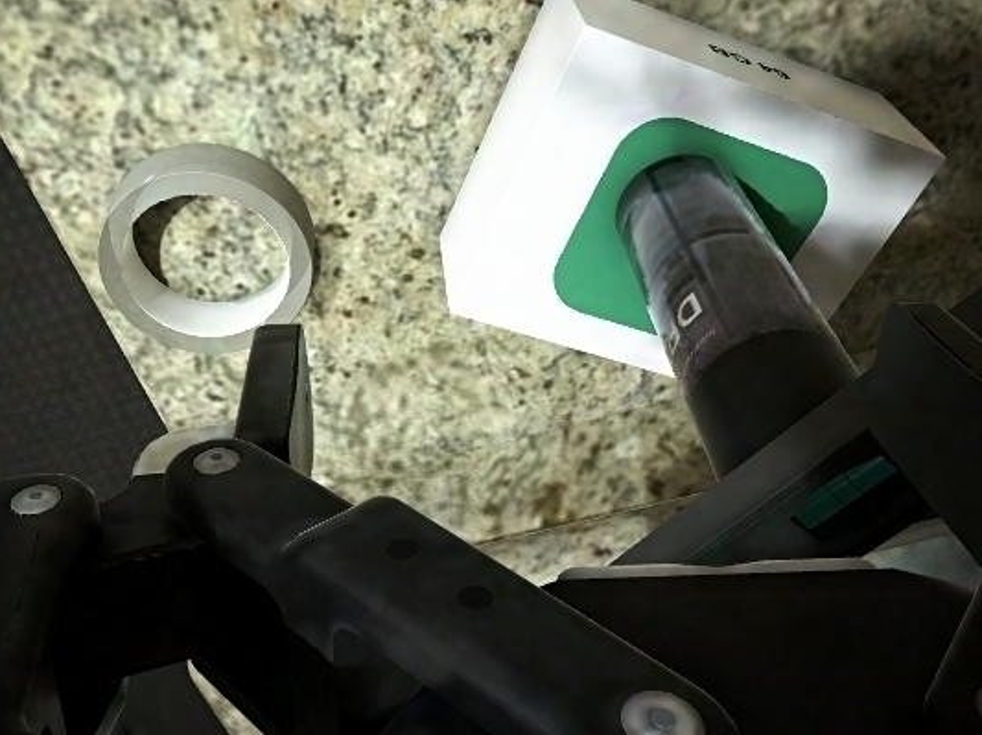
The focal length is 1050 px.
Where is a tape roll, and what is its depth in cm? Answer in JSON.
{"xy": [227, 319], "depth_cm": 52.3}
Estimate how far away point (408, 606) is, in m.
0.085
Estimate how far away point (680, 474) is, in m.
0.539
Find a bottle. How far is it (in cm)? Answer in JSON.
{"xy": [678, 266], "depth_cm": 36.7}
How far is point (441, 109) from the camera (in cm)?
48.0
